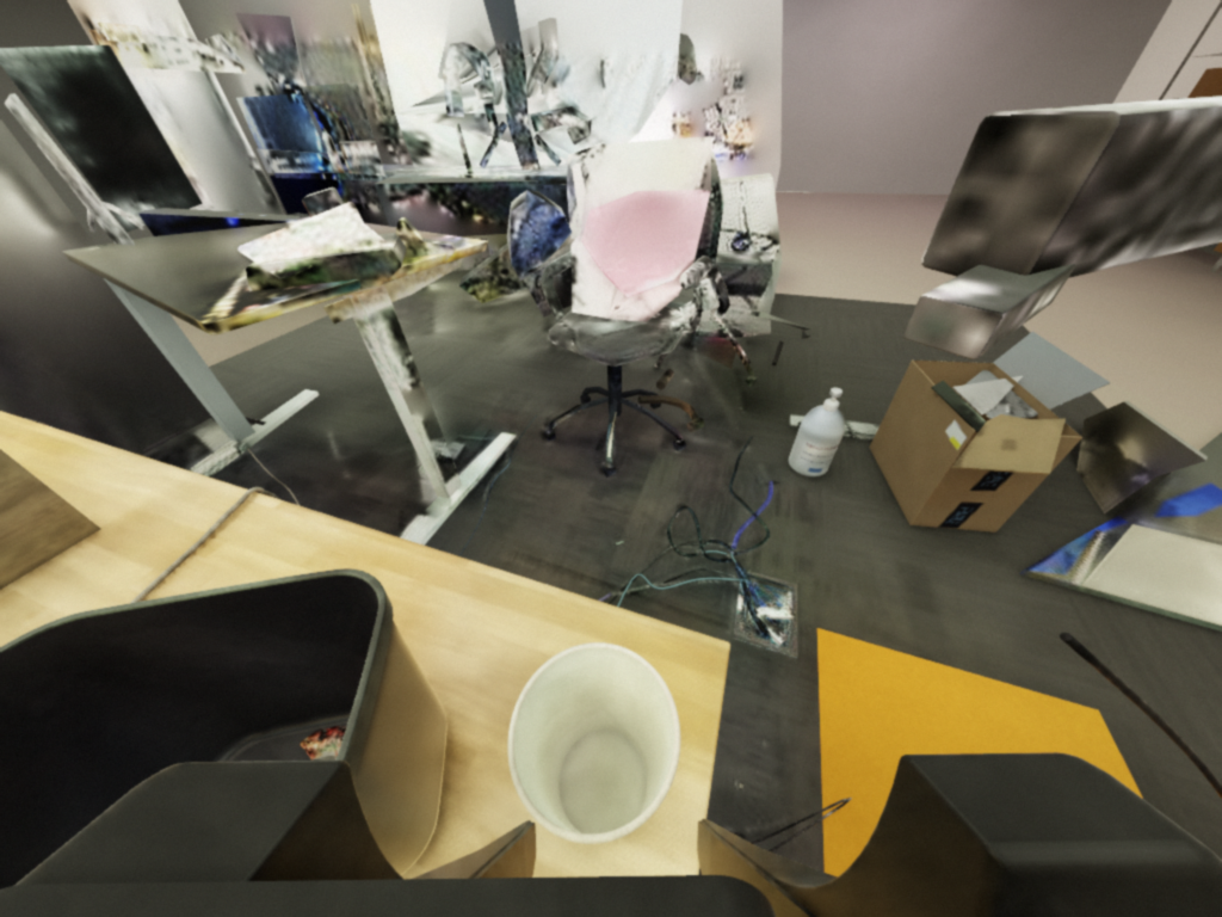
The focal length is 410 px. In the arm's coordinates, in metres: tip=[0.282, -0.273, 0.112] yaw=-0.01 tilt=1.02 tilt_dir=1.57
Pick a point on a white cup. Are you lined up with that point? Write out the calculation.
White cup: at (611, 742)
Going straight down, the gripper lands at: (622, 889)
Offset right in the picture ≈ -0.005 m
Offset up in the picture ≈ 0.073 m
Picture right, in the arm's axes = (cos(yaw), sin(yaw)) = (cos(-0.01), sin(-0.01)) = (1.000, -0.010)
Picture up, in the arm's axes = (-sin(yaw), cos(yaw)) = (0.010, 1.000)
Move = offset right × picture right + offset up × picture up = -0.005 × (1.000, -0.010) + 0.073 × (0.010, 1.000) = (-0.004, 0.073) m
New position = tip + move = (0.282, -0.273) + (-0.004, 0.073) = (0.278, -0.200) m
Distance to move = √((-0.004)² + 0.073²) = 0.073 m
Lined up (within 0.02 m)? 0.073 ≥ 0.02, so no
